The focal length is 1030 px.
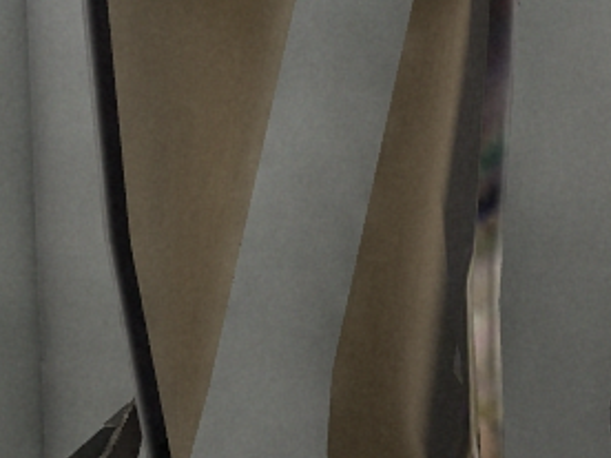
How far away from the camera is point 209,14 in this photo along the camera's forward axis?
0.513ft

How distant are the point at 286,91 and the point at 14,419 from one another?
0.511 ft

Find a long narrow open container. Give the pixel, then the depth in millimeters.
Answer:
(167, 160), 129 millimeters

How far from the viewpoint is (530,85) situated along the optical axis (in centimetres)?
36.1

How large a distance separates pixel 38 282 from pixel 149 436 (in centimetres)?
31.1

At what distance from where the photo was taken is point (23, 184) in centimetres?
40.5

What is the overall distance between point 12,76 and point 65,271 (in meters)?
0.079

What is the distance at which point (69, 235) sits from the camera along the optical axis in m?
0.406

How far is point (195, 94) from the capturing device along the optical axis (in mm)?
149

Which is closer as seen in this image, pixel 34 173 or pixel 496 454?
pixel 496 454

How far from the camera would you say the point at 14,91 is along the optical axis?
0.407 meters

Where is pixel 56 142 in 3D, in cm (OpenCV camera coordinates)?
(-9.8, -3.4, 41.2)

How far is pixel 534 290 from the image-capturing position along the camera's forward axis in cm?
35.3

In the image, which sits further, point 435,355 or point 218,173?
point 218,173

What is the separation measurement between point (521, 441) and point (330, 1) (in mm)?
174

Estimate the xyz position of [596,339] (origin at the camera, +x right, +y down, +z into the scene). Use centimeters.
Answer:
(9.9, 3.7, 34.5)

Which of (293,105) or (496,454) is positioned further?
(293,105)

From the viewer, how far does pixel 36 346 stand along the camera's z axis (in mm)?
401
